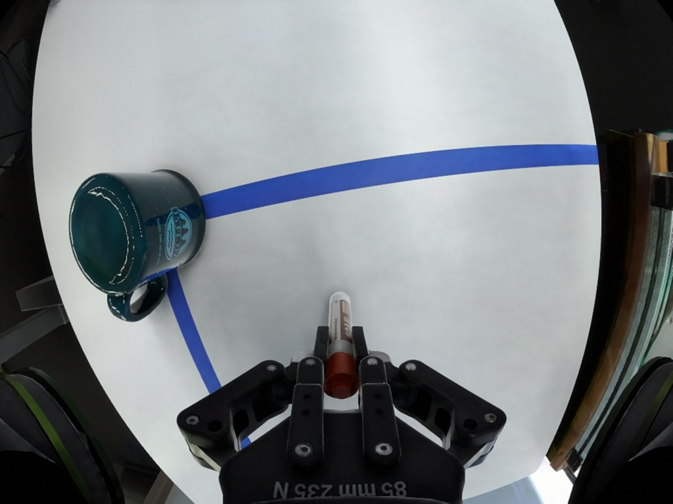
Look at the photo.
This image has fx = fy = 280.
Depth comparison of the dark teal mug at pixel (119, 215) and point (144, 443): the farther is point (144, 443).
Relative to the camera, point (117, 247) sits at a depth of 6.4 inches.
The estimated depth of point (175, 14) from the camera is 7.6 inches.
